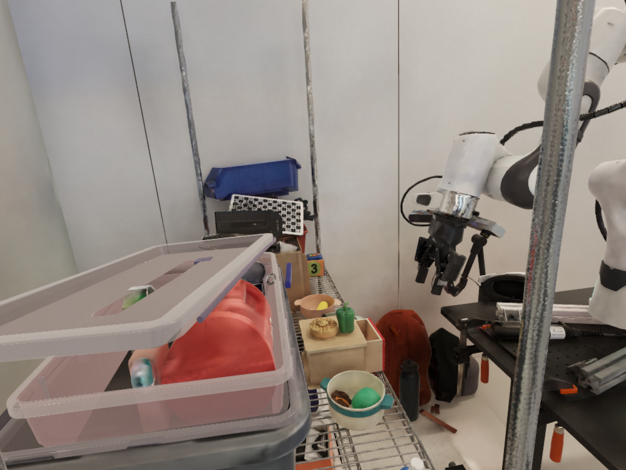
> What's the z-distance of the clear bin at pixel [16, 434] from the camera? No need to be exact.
43 cm
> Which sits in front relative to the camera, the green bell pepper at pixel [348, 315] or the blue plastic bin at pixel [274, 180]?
the green bell pepper
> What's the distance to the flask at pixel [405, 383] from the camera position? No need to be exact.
164 cm
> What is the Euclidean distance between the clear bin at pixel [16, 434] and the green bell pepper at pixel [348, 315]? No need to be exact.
64 cm
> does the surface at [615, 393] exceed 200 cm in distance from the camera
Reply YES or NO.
NO
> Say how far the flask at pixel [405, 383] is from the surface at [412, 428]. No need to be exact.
97 cm
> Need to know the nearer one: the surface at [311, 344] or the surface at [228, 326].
the surface at [228, 326]
